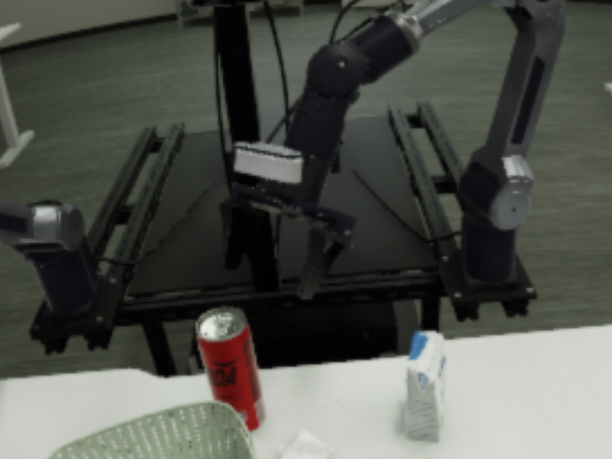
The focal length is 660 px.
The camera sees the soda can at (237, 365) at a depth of twenty-six inches.
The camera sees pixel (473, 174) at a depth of thirty-three inches.
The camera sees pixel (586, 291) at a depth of eighty-three inches.
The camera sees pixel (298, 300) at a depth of thirty-nine inches.
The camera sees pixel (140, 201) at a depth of forty-nine inches.
